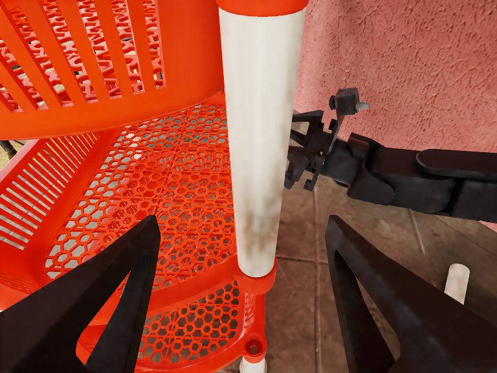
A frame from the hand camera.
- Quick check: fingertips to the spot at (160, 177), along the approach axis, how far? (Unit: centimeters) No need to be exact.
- Still 16 centimeters.
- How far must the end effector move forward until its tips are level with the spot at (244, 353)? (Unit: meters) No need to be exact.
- Close to 0.03 meters.
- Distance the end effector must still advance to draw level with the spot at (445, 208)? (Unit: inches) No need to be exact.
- Looks like 8 inches.
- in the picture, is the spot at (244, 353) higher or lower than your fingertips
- In the picture, the spot at (244, 353) appears lower than the fingertips.
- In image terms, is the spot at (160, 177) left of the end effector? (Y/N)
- Y
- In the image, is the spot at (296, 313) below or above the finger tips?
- The spot at (296, 313) appears below the finger tips in the image.
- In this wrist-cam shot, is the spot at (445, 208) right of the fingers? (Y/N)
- Y
